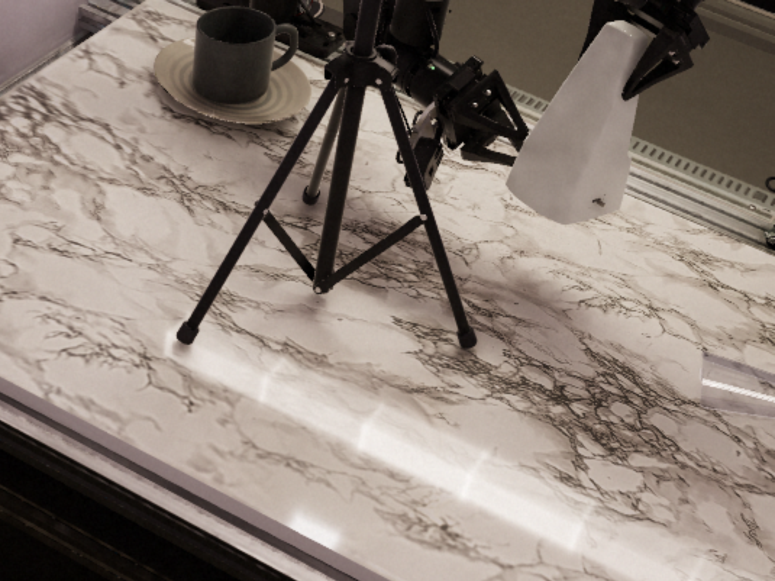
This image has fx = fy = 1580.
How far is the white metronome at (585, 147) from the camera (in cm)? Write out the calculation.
Actual size ~ 20.5 cm
Endpoints: (550, 218), (643, 33)
Size in pixels = sqrt((643 - 550)**2 + (218 - 33)**2) = 207 px
Distance = focal length * actual size / size in pixels = 1580 * 20.5 / 207 = 156.5 cm
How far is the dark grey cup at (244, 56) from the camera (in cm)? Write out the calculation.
Actual size ~ 12.0 cm
Endpoints: (241, 104), (249, 8)
Size in pixels = sqrt((249 - 241)**2 + (104 - 8)**2) = 96 px
Distance = focal length * actual size / size in pixels = 1580 * 12.0 / 96 = 197.5 cm
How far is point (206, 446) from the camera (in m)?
1.481
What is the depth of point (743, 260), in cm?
182.2
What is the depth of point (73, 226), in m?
1.702
